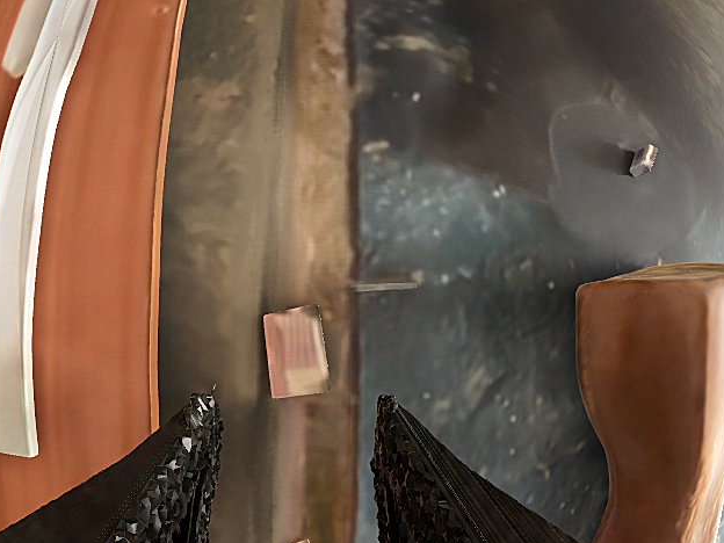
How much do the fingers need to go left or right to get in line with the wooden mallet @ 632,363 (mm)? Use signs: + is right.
124
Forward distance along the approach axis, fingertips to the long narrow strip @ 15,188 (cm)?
6.2
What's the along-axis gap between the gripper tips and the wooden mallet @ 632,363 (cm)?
3.0
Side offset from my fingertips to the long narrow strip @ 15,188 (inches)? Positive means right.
-4.1
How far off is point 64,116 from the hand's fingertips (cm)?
14.3
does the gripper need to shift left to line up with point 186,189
Yep
